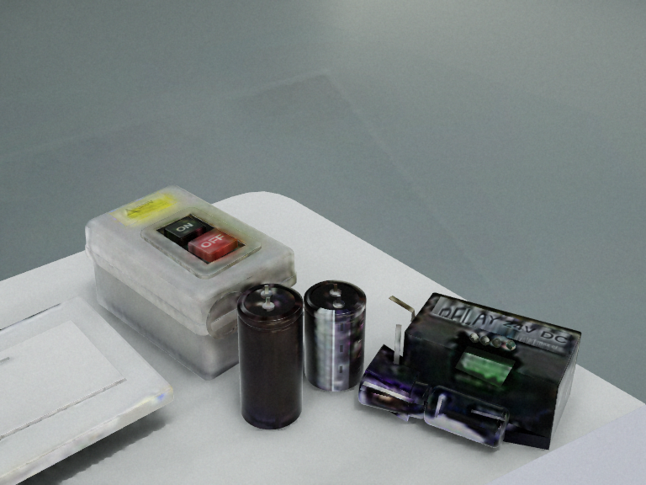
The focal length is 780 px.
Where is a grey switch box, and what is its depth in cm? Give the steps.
Location: (155, 281)
Endpoints: (136, 329), (221, 210)
Apparent size = √((221 - 136)² + (329 - 210)²) = 146 px
Actual size ≈ 7.5 cm
Depth = focal length · actual size / apparent size = 780 · 7.5 / 146 = 40.1 cm
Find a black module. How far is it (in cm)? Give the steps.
Location: (524, 367)
Endpoints: (381, 347), (568, 398)
Apparent size = √((568 - 381)² + (398 - 347)²) = 194 px
Actual size ≈ 8.5 cm
Depth = focal length · actual size / apparent size = 780 · 8.5 / 194 = 34.2 cm
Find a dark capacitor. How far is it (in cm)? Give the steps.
Location: (327, 308)
Endpoints: (335, 279), (335, 391)
Apparent size = 391 - 279 = 112 px
Actual size ≈ 5.2 cm
Depth = focal length · actual size / apparent size = 780 · 5.2 / 112 = 36.2 cm
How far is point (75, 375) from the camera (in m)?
0.339
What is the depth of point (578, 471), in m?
0.229
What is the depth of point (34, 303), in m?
0.427
